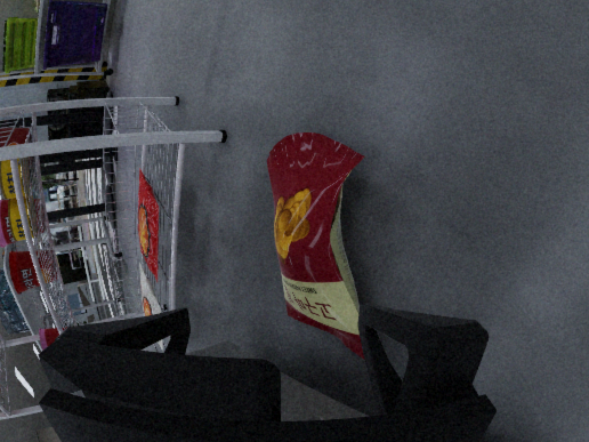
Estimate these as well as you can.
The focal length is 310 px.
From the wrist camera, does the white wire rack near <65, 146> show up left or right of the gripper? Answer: The white wire rack near <65, 146>? left.
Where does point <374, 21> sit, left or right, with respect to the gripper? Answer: Right, no doubt.
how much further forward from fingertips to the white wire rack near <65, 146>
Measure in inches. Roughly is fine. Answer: 8 inches ahead.
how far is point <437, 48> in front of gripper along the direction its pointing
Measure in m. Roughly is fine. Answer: Point <437, 48>: 0.09 meters.
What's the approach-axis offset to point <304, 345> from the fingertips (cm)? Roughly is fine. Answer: 21 centimeters.
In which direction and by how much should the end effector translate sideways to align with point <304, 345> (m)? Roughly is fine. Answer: It's 0.03 meters to the right.
